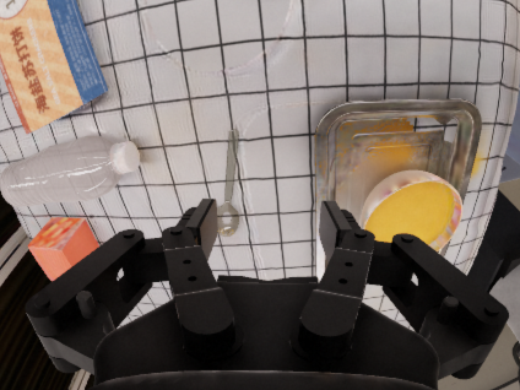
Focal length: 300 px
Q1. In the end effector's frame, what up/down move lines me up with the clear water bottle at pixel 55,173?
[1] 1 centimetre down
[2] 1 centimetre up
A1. [1]

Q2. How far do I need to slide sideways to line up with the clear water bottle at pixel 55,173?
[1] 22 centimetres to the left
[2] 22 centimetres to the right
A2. [1]

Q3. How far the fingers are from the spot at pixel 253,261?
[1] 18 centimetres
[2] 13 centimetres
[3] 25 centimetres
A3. [3]

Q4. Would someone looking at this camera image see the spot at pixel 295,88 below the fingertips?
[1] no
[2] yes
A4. [1]

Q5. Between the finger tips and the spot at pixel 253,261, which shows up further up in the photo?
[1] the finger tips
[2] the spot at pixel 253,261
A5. [1]

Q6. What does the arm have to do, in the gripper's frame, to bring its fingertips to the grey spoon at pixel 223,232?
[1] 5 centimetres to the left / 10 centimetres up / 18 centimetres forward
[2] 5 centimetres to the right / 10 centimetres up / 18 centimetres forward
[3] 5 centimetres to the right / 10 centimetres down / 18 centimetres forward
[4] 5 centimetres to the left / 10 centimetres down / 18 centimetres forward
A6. [4]

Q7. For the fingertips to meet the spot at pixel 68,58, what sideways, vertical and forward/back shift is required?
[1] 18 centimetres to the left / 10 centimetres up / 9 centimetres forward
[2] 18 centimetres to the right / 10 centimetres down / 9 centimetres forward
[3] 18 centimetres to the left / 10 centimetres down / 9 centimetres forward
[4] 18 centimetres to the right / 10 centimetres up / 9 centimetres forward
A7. [1]

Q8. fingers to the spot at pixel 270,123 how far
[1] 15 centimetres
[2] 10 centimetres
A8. [1]

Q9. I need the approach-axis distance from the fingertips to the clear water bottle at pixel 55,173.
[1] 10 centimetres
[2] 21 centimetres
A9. [1]

